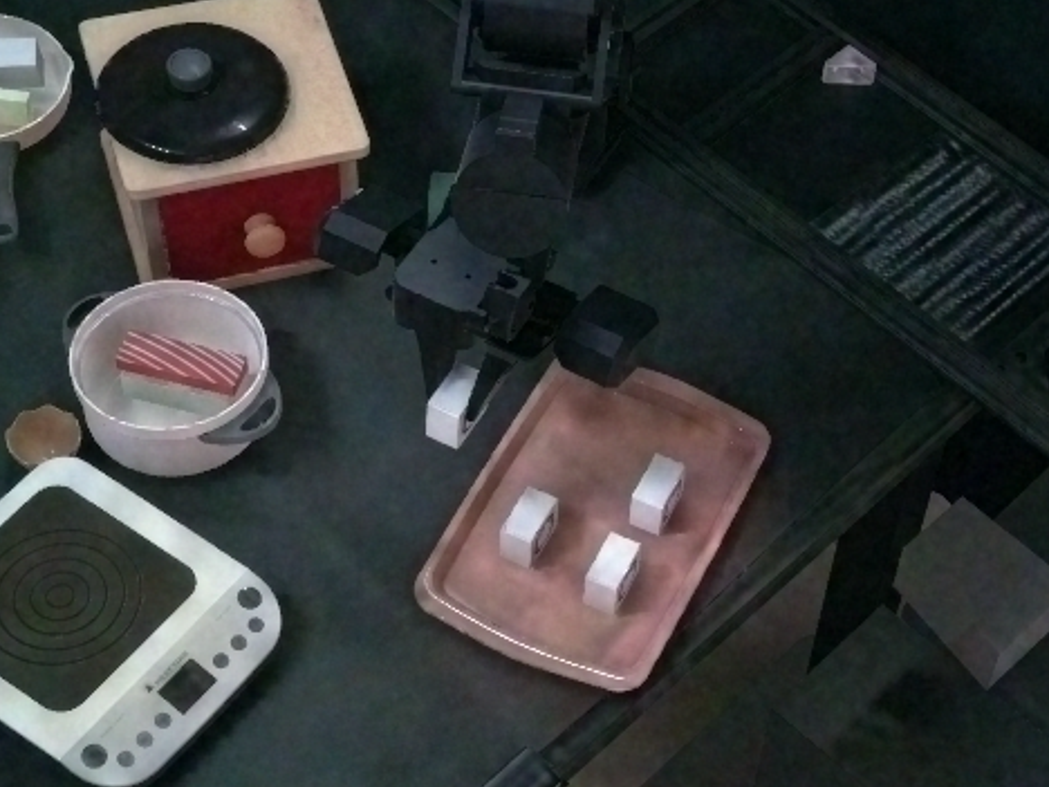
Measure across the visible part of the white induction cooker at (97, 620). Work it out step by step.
Actual span ≈ 15.7 cm
Opposite edges: (14, 739), (170, 518)
Span in the image = √((170 − 14)² + (739 − 518)²) = 271 px
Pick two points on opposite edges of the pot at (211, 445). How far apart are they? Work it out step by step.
Actual span ≈ 11.3 cm
Opposite edges: (78, 400), (268, 353)
Span in the image = √((268 − 78)² + (400 − 353)²) = 196 px
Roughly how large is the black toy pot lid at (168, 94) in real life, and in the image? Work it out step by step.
Actual span ≈ 11.7 cm
Opposite edges: (94, 94), (291, 94)
Span in the image = 291 − 94 = 197 px
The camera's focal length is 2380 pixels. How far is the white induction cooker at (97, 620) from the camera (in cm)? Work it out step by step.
Depth = focal length × actual span ÷ span in the image = 2380 × 15.7 ÷ 271 = 137.9 cm
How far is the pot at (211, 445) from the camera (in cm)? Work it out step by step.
Depth = focal length × actual span ÷ span in the image = 2380 × 11.3 ÷ 196 = 137.2 cm
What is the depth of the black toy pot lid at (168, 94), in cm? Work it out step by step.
Depth = focal length × actual span ÷ span in the image = 2380 × 11.7 ÷ 197 = 141.4 cm
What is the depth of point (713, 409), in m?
1.487
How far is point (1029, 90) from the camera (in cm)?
169.1
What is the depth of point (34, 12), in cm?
163.4
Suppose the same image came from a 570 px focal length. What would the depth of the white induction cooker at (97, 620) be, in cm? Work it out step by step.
Depth = focal length × actual span ÷ span in the image = 570 × 15.7 ÷ 271 = 33.0 cm
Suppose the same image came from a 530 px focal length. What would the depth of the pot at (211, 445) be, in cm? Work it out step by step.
Depth = focal length × actual span ÷ span in the image = 530 × 11.3 ÷ 196 = 30.6 cm
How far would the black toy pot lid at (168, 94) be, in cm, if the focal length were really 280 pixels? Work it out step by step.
Depth = focal length × actual span ÷ span in the image = 280 × 11.7 ÷ 197 = 16.6 cm
